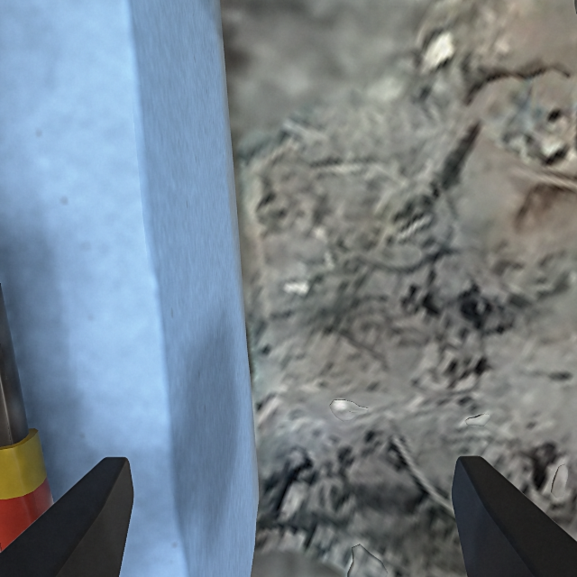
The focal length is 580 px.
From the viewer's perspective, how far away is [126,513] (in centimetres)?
10.2

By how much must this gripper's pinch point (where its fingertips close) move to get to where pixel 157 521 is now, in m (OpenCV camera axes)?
(-0.035, 0.026, 0.044)

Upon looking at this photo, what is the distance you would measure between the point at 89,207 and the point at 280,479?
0.283 meters

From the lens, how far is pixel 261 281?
0.346 metres

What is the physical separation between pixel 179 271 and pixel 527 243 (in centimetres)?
24.5

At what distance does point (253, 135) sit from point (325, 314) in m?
0.113

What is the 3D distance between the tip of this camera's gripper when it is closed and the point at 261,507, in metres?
0.285

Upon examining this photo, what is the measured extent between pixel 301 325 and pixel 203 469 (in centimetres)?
17.3

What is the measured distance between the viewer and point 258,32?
1.069ft

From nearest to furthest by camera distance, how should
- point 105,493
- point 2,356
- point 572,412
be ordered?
point 105,493 → point 2,356 → point 572,412

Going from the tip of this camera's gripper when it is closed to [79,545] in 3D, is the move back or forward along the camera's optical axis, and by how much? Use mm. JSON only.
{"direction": "back", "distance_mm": 25}

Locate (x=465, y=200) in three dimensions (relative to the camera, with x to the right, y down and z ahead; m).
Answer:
(0.106, -0.052, 0.346)

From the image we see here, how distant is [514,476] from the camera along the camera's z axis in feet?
1.228

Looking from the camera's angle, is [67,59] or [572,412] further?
[572,412]

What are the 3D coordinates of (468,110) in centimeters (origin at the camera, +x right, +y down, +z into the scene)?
(10.4, -10.3, 33.6)

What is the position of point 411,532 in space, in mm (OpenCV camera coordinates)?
(80, 159, 378)

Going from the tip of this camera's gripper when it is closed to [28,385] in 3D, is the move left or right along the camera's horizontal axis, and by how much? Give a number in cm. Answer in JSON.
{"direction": "left", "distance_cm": 6.6}

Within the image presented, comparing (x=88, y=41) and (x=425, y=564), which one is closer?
(x=88, y=41)

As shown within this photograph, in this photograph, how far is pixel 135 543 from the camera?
152 millimetres

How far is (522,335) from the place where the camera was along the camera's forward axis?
1.145 ft

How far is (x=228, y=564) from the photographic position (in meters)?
0.223

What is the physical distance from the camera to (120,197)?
13.9cm

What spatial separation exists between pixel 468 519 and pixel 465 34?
29.9 centimetres

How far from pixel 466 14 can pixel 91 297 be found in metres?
0.279

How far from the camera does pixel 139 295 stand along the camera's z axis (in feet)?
0.467

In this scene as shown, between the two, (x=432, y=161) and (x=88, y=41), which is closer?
(x=88, y=41)

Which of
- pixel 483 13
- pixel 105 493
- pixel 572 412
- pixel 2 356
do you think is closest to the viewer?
pixel 105 493
